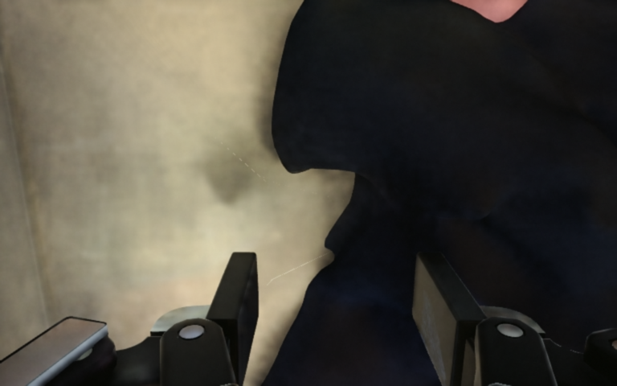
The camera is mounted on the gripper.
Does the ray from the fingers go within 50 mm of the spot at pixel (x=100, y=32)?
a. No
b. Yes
a
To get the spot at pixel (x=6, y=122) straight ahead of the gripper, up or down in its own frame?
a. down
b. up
b
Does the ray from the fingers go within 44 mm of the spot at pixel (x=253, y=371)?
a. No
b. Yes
a
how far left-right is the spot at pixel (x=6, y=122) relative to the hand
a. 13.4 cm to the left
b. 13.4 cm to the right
a
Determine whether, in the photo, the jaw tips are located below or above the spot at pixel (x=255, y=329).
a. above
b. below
a
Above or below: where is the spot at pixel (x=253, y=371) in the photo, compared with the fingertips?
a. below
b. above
a
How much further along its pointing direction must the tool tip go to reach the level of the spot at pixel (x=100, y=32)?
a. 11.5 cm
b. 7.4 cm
b
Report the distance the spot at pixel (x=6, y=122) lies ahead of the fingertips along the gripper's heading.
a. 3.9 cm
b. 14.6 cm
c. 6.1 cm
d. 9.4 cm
c
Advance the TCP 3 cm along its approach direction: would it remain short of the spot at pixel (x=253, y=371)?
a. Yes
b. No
a
